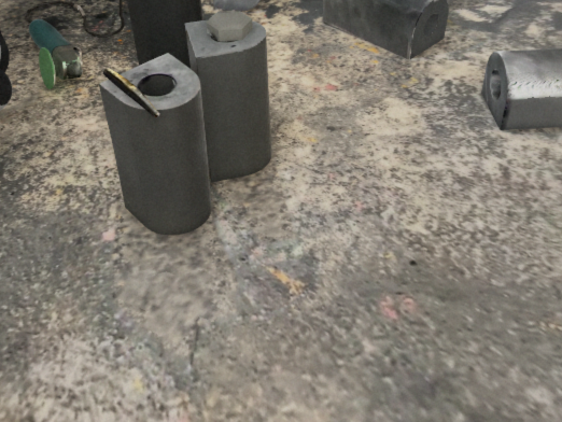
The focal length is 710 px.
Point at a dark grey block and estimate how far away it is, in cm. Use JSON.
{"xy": [160, 146], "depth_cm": 116.8}
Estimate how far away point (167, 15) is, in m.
1.553
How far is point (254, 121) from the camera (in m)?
1.354
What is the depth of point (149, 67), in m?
1.212
